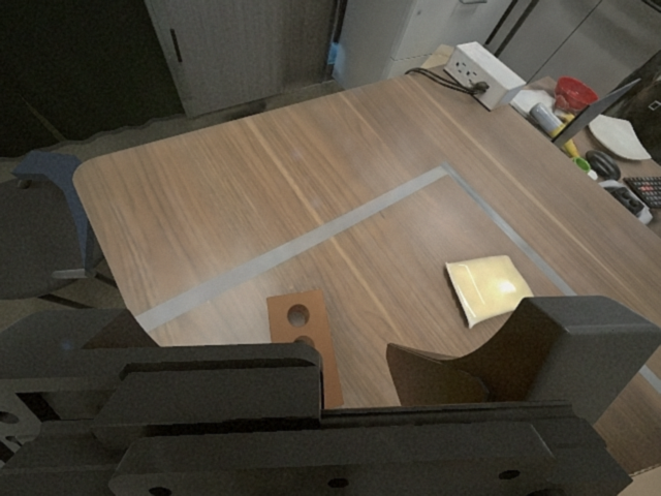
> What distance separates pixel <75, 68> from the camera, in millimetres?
The camera is 1042 mm from pixel <75, 68>.
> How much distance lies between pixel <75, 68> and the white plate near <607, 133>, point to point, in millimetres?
roughly 2078 mm
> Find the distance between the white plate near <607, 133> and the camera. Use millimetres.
Somewhere near 896 mm.
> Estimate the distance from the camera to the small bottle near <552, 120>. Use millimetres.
I'd say 793 mm.
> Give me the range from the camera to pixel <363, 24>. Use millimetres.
Around 1451 mm.
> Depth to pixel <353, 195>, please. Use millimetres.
The camera is 350 mm from pixel <353, 195>.
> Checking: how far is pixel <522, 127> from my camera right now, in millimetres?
It's roughly 503 mm from the lens.
